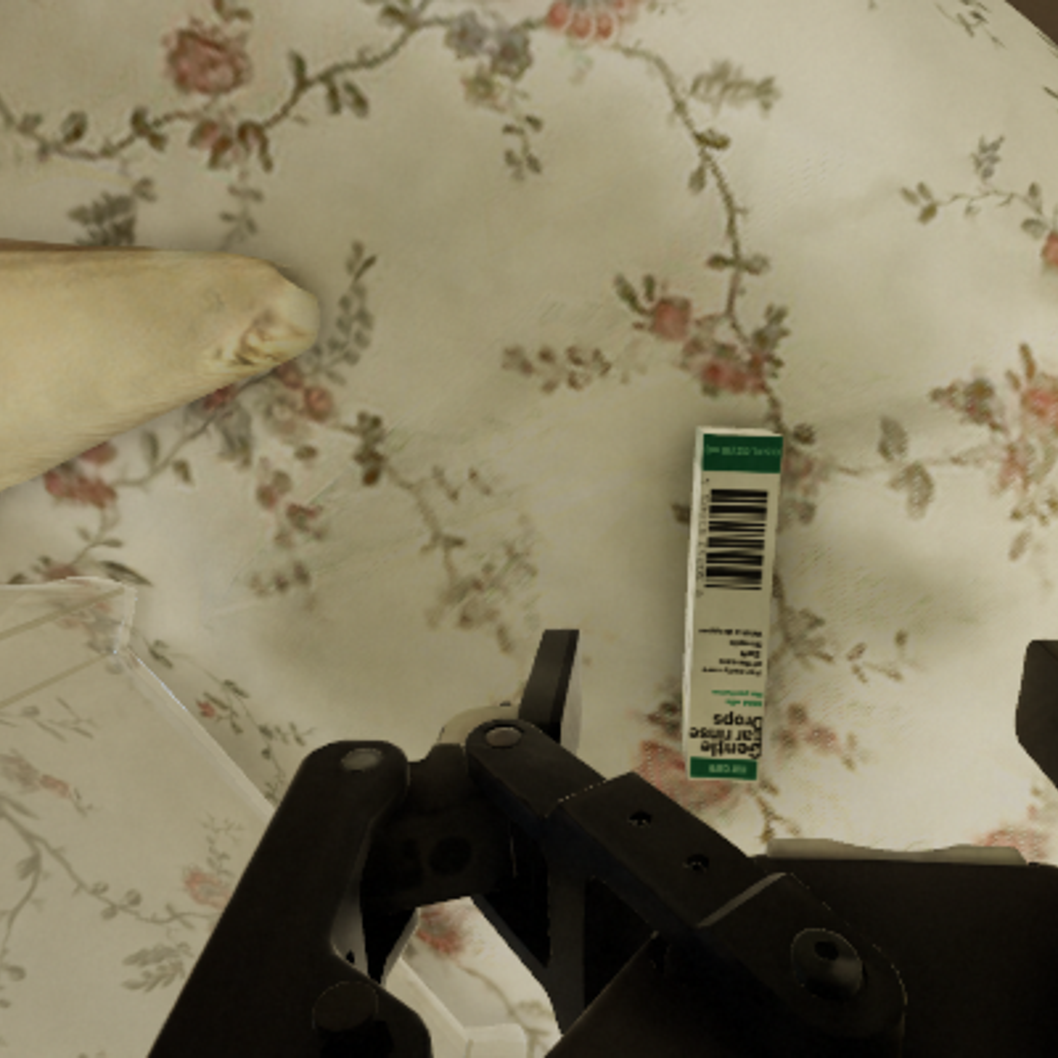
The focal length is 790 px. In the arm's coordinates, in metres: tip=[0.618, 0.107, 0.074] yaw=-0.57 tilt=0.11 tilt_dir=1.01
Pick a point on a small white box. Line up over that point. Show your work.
Small white box: at (723, 694)
Where the gripper would land: (752, 586)
Offset right in the image ≈ -0.008 m
Offset up in the image ≈ -0.032 m
Image right, in the arm's axes = (cos(yaw), sin(yaw)) = (cos(-0.57), sin(-0.57)) = (0.842, -0.540)
Image up, in the arm's axes = (-sin(yaw), cos(yaw)) = (0.540, 0.842)
Move = offset right × image right + offset up × image up = -0.008 × (0.842, -0.540) + (-0.032) × (0.540, 0.842) = (-0.024, -0.023) m
New position = tip + move = (0.618, 0.107) + (-0.024, -0.023) = (0.594, 0.084) m
Distance to move = √((-0.024)² + (-0.023)²) = 0.033 m
Lined up before moving (within 0.02 m)? 0.033 ≥ 0.02, so no
